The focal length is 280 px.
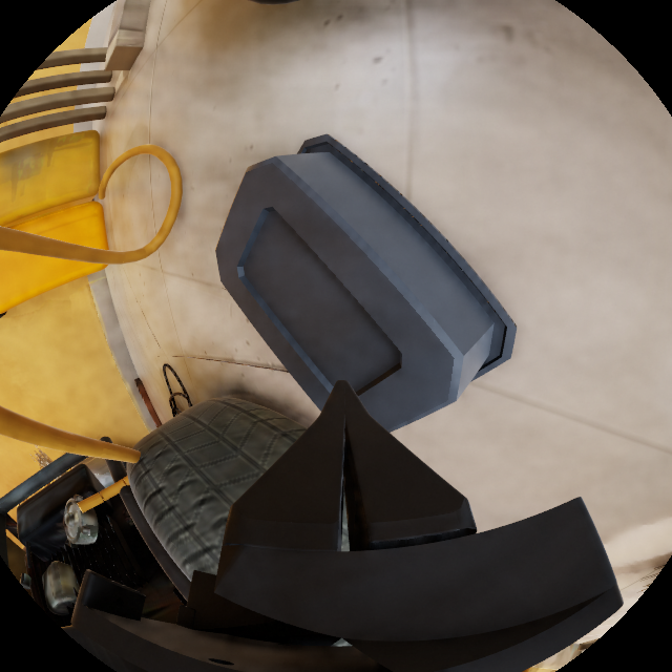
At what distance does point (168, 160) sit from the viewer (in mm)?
246

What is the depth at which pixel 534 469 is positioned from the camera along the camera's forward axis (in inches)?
5.89

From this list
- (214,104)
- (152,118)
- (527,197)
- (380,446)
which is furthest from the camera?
(152,118)

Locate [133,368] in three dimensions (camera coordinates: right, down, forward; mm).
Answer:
(-922, 146, 1023)

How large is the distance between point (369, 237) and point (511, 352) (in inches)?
3.98

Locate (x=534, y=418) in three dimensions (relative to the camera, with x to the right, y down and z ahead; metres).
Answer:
(0.127, 0.053, 0.140)

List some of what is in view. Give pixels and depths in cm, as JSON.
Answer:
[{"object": "dark grey plastic tub", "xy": [395, 318], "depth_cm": 11.2}, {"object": "orange hose", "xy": [61, 250], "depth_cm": 13.5}]

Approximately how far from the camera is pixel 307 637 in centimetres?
5.0

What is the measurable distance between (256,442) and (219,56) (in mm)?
383

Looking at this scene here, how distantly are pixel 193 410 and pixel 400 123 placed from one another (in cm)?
35.4

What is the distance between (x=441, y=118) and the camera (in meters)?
0.106

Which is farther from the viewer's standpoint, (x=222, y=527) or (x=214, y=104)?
(x=214, y=104)

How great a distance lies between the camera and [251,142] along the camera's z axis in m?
0.182

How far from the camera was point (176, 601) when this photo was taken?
6.67 inches

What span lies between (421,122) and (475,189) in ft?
0.156

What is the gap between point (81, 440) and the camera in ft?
0.412

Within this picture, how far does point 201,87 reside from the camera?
18.4 cm

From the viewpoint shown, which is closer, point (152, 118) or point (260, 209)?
point (260, 209)
